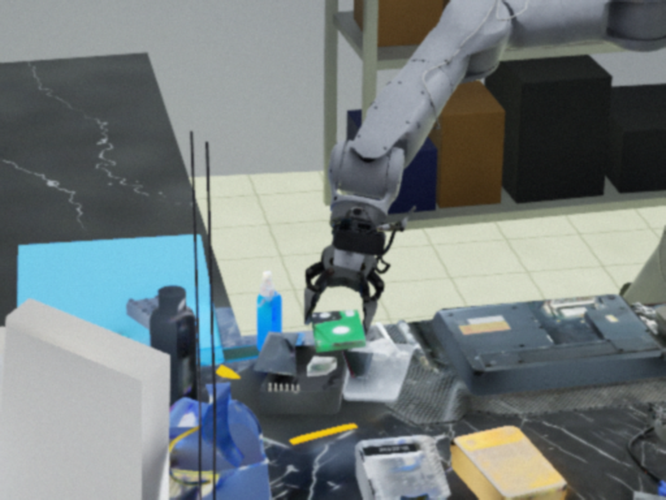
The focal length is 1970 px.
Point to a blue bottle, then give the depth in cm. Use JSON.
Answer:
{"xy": [272, 319], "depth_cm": 287.3}

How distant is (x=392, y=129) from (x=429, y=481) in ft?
1.867

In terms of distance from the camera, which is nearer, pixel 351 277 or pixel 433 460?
pixel 433 460

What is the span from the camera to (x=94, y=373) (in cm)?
210.2

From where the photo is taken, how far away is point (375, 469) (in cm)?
251.6

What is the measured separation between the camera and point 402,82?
287.9 centimetres

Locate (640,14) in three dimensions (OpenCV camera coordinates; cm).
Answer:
(47.4, -36.2, 303.5)

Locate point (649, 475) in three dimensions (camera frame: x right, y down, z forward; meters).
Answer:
(0.417, 0.297, 2.593)

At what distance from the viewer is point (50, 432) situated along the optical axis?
2.159 meters

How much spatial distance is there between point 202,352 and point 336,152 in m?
0.358

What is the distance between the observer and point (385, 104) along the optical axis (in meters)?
2.848

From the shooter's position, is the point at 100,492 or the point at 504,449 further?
the point at 504,449

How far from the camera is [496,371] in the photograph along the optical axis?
9.119 feet

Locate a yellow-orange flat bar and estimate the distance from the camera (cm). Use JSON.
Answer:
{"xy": [299, 438], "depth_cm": 267.2}

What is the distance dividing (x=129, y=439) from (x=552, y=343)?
3.011ft

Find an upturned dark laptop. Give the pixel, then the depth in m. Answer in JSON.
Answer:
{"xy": [605, 341], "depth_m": 2.848}

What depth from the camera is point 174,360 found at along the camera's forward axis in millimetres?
2688

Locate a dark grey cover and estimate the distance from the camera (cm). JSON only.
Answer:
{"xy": [276, 353], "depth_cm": 279.7}

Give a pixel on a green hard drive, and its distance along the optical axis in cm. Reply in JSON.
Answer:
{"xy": [325, 326], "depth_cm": 276.1}

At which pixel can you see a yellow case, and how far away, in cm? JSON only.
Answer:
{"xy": [491, 453], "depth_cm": 256.5}

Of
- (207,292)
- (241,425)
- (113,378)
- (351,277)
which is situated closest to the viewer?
(113,378)

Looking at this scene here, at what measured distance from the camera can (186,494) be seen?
7.754 feet

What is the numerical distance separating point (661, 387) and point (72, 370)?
102.6cm
